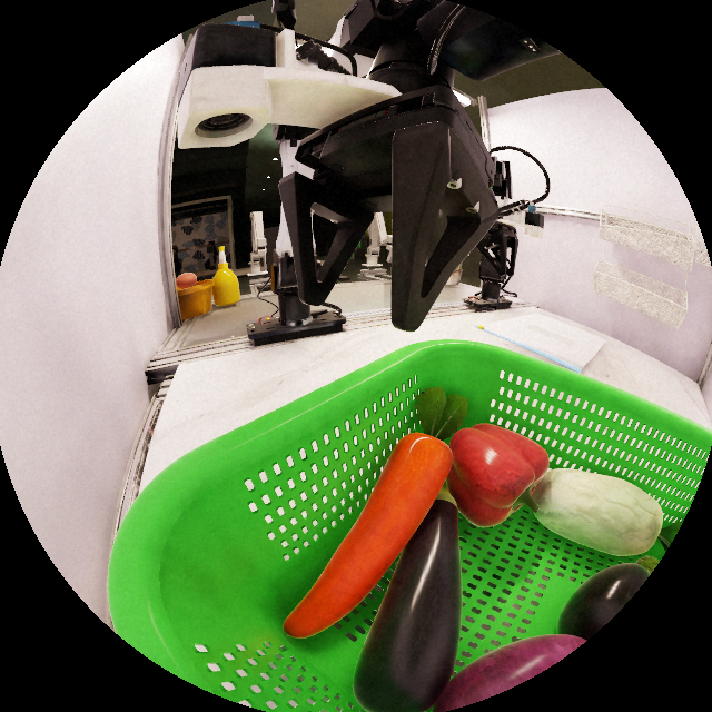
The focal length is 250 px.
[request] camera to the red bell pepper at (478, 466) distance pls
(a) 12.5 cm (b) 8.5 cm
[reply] (a) 12.5 cm
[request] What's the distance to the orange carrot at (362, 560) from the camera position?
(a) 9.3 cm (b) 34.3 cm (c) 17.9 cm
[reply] (a) 9.3 cm
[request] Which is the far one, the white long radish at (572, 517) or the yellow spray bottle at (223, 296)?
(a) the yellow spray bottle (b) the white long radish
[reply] (a) the yellow spray bottle
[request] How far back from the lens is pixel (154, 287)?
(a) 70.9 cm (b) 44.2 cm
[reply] (b) 44.2 cm
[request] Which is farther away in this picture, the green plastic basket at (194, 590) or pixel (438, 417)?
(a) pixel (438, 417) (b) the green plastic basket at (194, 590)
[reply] (a) pixel (438, 417)
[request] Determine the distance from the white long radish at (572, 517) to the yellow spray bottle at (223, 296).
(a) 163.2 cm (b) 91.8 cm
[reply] (b) 91.8 cm
